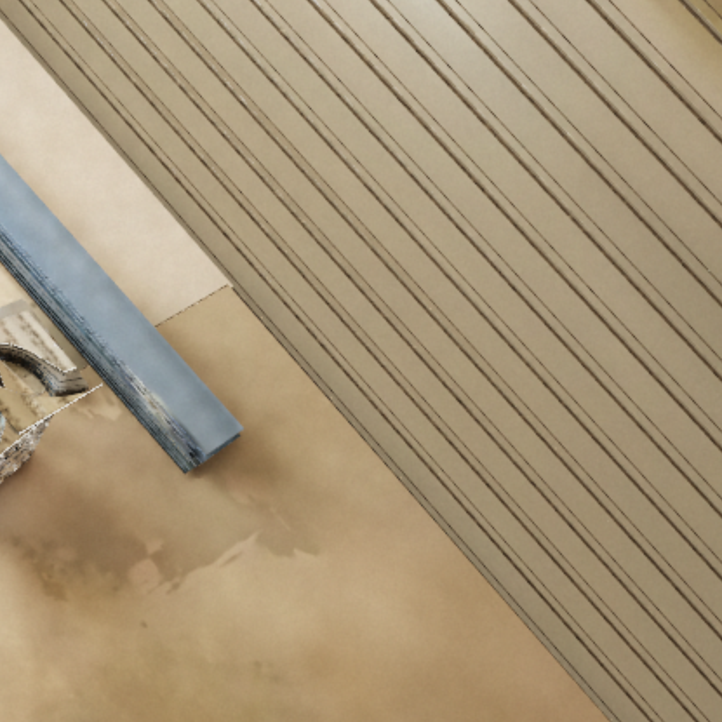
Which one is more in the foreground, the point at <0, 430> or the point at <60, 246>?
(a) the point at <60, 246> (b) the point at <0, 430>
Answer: (b)
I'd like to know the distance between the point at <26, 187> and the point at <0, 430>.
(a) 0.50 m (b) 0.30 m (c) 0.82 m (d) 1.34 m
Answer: (a)
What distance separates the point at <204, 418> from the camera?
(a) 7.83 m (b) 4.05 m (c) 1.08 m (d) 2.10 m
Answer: (d)
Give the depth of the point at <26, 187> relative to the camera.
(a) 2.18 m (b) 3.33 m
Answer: (a)
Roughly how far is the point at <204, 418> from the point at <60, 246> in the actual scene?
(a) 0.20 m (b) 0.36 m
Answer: (b)
